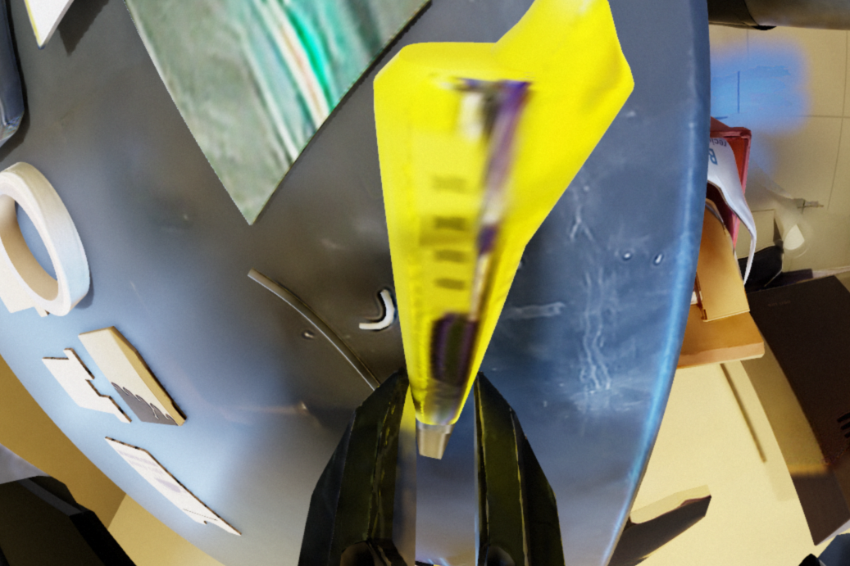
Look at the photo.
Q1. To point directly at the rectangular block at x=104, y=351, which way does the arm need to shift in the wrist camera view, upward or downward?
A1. down

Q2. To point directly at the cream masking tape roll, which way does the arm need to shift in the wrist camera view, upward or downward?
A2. up

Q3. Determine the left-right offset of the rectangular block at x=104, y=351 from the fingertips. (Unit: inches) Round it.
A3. 9 in to the left

